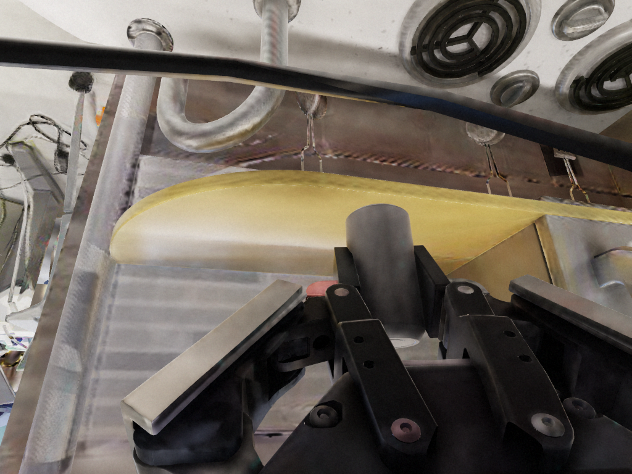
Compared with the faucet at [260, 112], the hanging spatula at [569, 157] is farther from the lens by 18.7 centimetres.
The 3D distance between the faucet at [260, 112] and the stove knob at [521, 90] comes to 35.3 centimetres.
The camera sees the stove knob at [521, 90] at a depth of 45.0 centimetres.
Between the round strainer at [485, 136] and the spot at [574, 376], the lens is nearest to the spot at [574, 376].
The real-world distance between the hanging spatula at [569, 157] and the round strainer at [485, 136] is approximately 10.3 centimetres.
